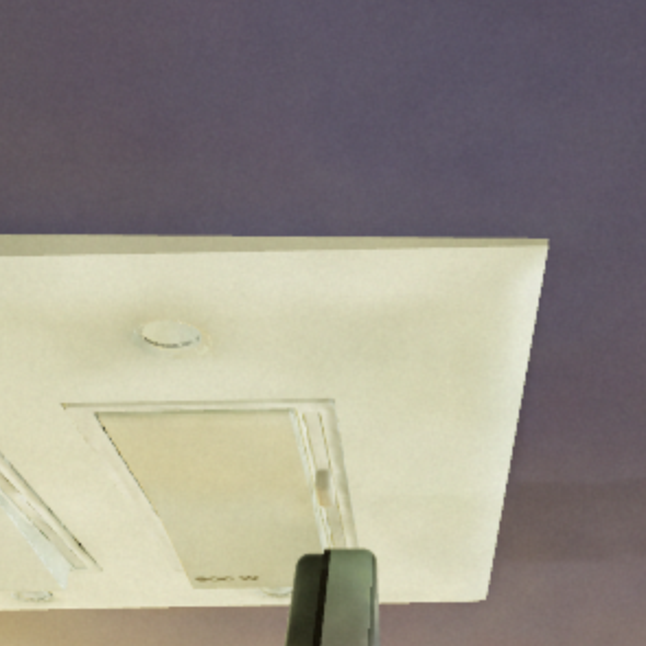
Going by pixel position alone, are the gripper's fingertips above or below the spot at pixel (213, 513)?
Below

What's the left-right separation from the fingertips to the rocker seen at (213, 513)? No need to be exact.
2 cm to the left

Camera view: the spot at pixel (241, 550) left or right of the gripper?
Left

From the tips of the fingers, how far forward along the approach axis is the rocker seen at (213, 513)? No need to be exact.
~1 cm

